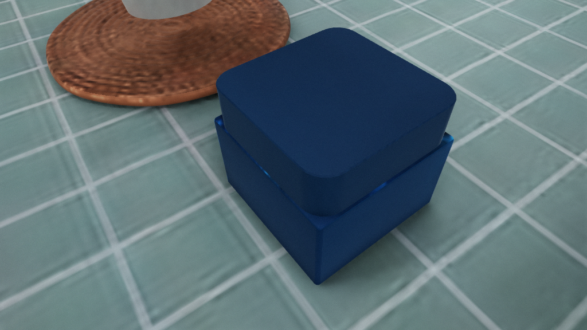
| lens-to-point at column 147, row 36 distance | 24.9 cm. |
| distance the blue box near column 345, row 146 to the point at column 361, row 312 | 6.1 cm. |
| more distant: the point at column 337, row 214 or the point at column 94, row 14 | The point at column 94, row 14. |
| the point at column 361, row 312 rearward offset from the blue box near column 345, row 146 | 2.4 cm. |
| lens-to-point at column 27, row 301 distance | 13.8 cm. |
